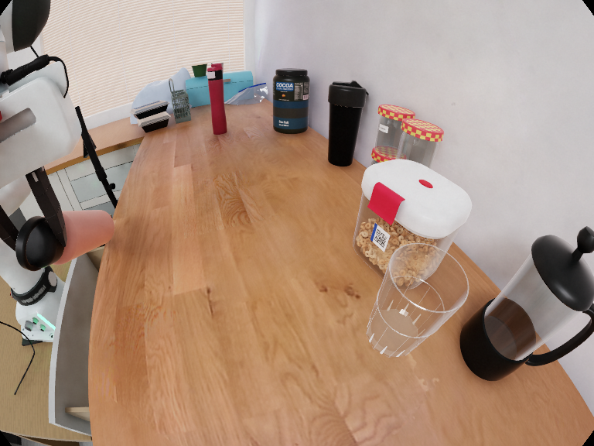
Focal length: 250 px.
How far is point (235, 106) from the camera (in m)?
1.22
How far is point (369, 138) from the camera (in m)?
0.61
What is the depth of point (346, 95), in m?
0.52
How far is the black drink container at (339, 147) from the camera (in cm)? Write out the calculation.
Physical size ≈ 7.4 cm
Edges: (328, 134), (357, 137)
Size in pixels = √((357 − 328)² + (137 − 134)²) = 29 px
Depth = focal length × physical size / size in pixels = 250 × 7.4 / 29 = 63.8 cm
